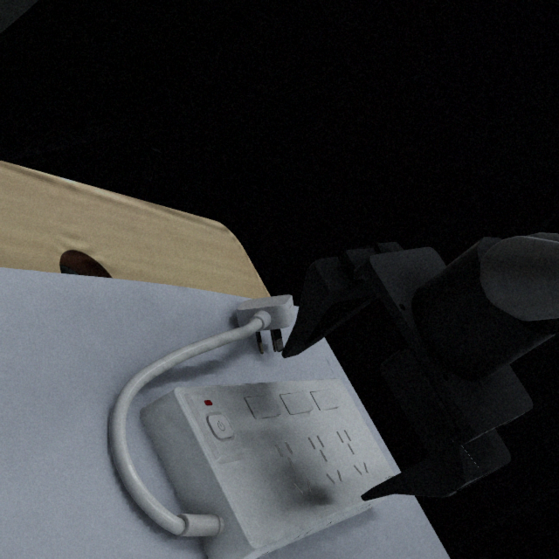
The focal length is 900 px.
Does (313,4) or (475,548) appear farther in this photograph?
(475,548)

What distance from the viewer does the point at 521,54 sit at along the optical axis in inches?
56.74

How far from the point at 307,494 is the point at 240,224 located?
1.17 meters

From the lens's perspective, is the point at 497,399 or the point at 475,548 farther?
the point at 475,548

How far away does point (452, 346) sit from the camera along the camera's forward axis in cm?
42.6

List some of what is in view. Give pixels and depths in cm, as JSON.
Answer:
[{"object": "white power cord", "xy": [272, 314], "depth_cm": 59.3}, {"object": "white power strip", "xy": [309, 479], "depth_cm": 50.1}]

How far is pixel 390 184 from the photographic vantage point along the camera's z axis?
1.51 meters

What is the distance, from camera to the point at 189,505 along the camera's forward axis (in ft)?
1.41

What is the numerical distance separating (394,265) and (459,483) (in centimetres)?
11.2

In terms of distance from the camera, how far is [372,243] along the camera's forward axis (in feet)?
4.96

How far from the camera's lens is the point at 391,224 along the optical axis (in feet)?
4.92

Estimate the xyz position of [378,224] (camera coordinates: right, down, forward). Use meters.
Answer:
(0.167, -0.092, 1.511)

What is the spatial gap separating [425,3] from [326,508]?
3.867ft

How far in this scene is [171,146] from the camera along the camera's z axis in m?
1.67

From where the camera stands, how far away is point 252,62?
1488 millimetres

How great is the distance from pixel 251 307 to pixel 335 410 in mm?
88

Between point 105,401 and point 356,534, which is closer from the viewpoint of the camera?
point 105,401

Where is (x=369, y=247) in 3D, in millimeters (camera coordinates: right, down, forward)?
(50, -18, 496)
